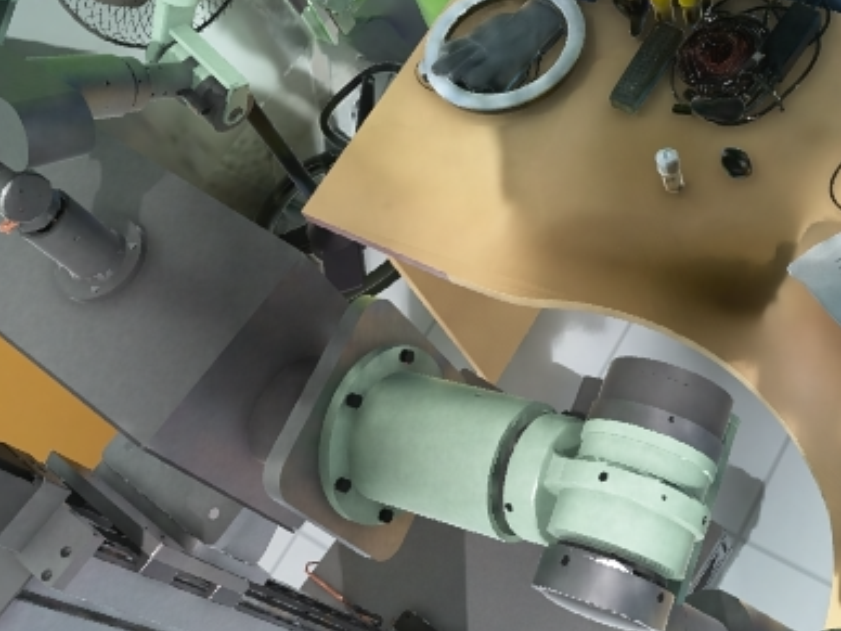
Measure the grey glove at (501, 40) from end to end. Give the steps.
True size ≈ 19.1 cm
Edge pixels: (457, 85), (542, 0)
Size in pixels = √((542 − 457)² + (85 − 0)²) = 120 px
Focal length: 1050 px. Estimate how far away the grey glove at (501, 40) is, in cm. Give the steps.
Depth = focal length × true size ÷ size in pixels = 1050 × 19.1 ÷ 120 = 167.1 cm
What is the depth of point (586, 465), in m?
0.627
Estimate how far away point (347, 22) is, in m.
1.429
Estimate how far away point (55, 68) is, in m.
1.143
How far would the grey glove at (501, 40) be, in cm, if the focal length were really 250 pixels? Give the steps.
Depth = focal length × true size ÷ size in pixels = 250 × 19.1 ÷ 120 = 39.8 cm
